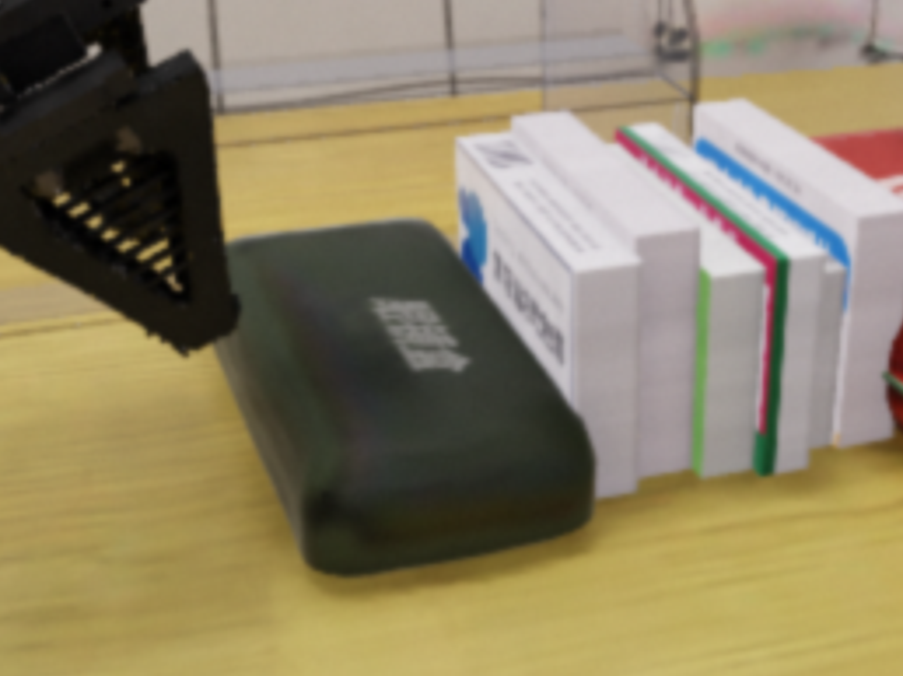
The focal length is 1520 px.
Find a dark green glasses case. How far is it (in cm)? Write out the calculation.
Position in the image: (379, 390)
Edges: (255, 447), (519, 336)
Apparent size = sqrt((519 - 255)^2 + (447 - 336)^2) = 286 px
True size: about 8.7 cm
Distance from the camera = focal length * true size / apparent size = 1520 * 8.7 / 286 = 46.2 cm
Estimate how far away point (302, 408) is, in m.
0.436
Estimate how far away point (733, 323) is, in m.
0.449
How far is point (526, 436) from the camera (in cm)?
42.4
